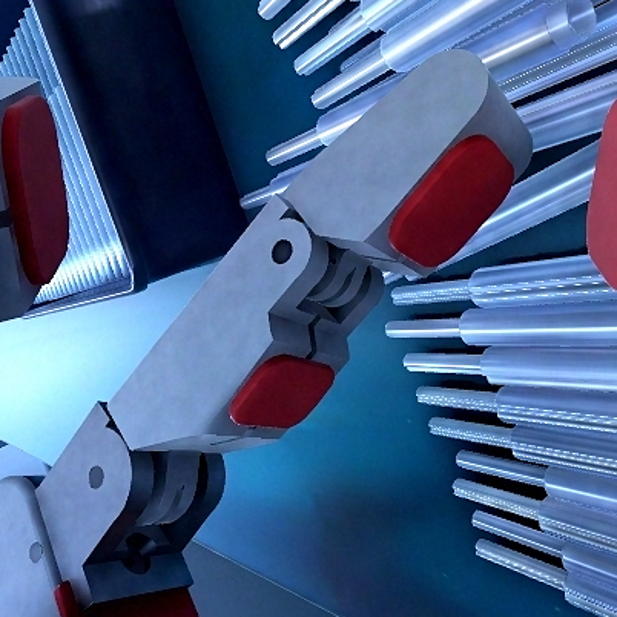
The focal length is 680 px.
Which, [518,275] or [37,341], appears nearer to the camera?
[518,275]

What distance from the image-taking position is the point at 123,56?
28.6 centimetres

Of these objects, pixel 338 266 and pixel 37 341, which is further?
pixel 37 341

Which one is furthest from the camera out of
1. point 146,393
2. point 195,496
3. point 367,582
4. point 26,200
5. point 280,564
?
point 280,564

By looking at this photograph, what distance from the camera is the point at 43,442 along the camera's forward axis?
0.97 m

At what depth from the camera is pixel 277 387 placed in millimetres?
164

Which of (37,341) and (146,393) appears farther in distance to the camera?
(37,341)

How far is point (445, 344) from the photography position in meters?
0.24

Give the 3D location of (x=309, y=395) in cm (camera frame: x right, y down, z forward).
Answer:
(0.0, 2.3, 17.6)

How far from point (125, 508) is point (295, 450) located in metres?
0.20

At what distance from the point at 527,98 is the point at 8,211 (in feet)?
0.44

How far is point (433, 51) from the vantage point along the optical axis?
17.8cm

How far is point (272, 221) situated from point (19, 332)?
0.77 metres

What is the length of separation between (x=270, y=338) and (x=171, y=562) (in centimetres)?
8.5

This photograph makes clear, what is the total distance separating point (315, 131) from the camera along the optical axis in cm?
22.7

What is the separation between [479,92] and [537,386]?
96 millimetres

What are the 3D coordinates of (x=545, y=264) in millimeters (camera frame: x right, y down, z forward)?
(64, -12, 185)

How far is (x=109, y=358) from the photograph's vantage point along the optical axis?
1.865 ft

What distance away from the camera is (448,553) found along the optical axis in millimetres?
281

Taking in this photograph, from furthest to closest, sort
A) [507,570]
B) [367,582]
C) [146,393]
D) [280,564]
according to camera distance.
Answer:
[280,564] → [367,582] → [507,570] → [146,393]

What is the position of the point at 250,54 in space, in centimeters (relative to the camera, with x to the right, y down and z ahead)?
(-2.3, -10.1, 27.1)

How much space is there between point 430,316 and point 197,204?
4.73 inches

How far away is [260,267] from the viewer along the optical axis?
0.522 feet
